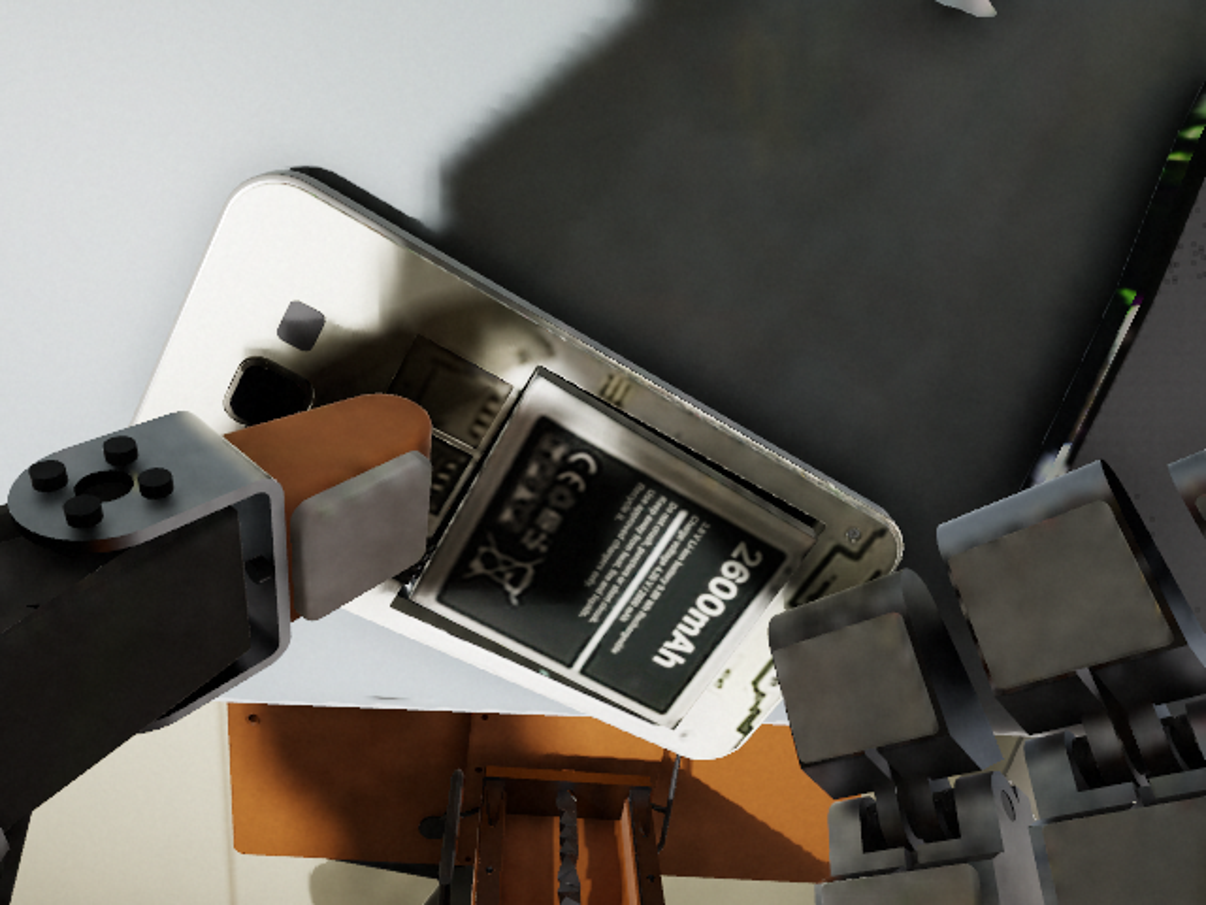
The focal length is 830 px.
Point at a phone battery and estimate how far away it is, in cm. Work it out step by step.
Position in the image: (583, 519)
Endpoints: (473, 481), (745, 637)
Size in pixels = sqrt((745 - 473)^2 + (637 - 481)^2) = 314 px
Real size: about 6.4 cm
Distance from the camera = focal length * real size / size in pixels = 830 * 6.4 / 314 = 16.9 cm
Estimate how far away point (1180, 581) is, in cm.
17.7
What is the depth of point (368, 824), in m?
0.77
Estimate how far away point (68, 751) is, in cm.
10.0
